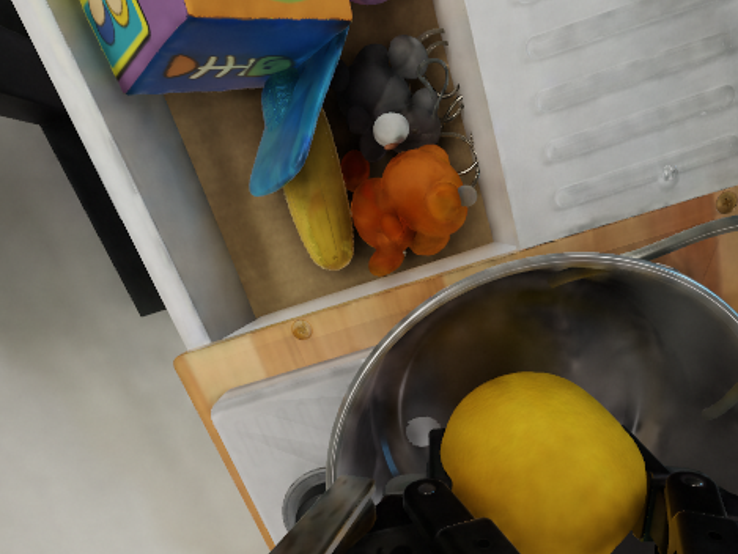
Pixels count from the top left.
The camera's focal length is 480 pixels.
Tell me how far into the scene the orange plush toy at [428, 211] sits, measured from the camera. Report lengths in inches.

10.0 in

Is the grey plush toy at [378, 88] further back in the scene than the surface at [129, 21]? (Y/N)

Y

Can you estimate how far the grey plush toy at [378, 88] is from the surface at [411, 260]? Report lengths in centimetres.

8.9 cm

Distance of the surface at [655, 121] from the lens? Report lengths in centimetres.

19.8 cm

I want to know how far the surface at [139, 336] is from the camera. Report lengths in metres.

0.857 m

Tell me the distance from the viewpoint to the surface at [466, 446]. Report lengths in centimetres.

11.3 cm

